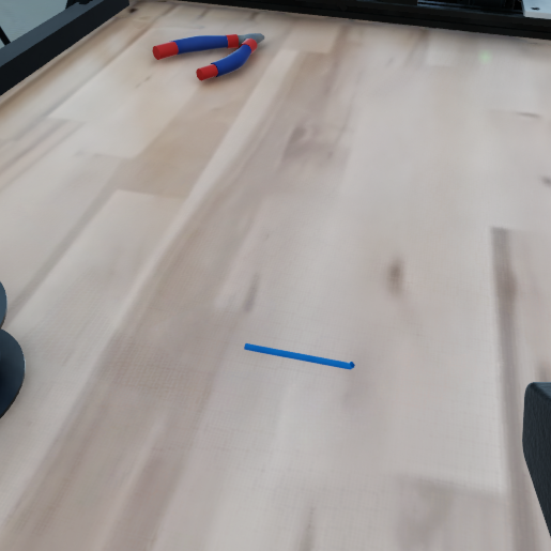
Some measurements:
What's the camera's distance to point (443, 481)? -> 0.250 m
Which is at less depth: point (473, 311) or point (120, 159)? -> point (473, 311)
what depth is point (275, 134) at -> 0.441 m
Which is farther out, point (409, 51) or point (333, 514)? -> point (409, 51)
